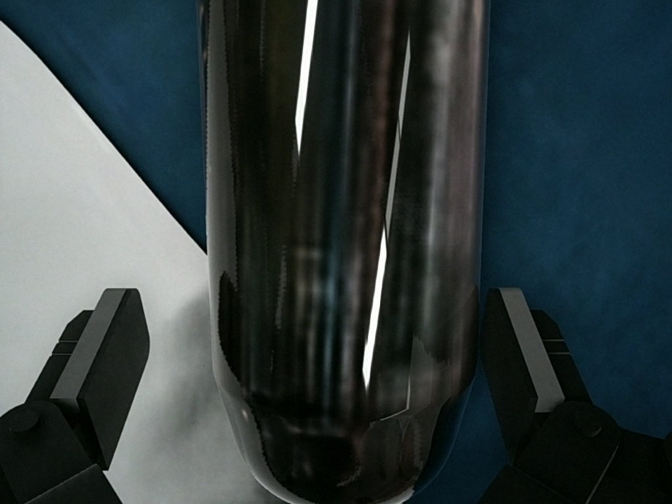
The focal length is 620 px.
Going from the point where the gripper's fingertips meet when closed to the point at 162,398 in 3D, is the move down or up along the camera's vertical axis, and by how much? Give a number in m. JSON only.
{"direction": "down", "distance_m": 0.032}

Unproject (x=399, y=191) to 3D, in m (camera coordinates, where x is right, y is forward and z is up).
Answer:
(0.012, 0.118, 0.011)

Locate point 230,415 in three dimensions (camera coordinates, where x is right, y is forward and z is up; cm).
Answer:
(-2.4, 14.3, -3.8)

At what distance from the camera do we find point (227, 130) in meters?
0.124

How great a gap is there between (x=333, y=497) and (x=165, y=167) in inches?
4.10

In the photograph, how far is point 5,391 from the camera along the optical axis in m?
0.187

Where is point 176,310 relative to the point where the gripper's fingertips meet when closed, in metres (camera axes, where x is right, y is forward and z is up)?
(-0.042, 0.024, -0.005)

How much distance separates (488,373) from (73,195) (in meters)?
0.125

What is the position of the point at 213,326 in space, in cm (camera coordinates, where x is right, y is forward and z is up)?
(-2.8, 14.2, -1.7)

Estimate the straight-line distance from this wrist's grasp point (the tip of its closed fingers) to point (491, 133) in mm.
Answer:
72

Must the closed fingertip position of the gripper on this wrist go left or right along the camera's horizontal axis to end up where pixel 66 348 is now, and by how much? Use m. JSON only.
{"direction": "left", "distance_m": 0.053}

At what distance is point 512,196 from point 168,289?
105mm

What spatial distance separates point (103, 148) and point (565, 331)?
0.148 m

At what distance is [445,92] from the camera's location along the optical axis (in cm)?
11.9

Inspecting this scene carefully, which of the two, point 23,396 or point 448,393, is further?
point 23,396

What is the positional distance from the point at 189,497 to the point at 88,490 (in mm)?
108

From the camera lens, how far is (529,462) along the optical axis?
0.341 ft

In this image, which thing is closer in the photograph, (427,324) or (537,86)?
(427,324)

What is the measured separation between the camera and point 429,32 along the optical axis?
11.5 centimetres

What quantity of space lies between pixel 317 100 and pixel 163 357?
10.5 centimetres

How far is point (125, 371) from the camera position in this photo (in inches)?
5.50

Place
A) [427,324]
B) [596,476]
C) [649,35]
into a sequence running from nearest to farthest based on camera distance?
1. [596,476]
2. [427,324]
3. [649,35]

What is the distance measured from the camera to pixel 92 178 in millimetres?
177

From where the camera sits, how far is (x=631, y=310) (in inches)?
7.41

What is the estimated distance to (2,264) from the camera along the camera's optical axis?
0.181 metres

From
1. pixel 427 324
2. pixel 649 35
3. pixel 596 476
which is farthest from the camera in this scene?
pixel 649 35

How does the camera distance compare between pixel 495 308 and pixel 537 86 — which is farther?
pixel 537 86
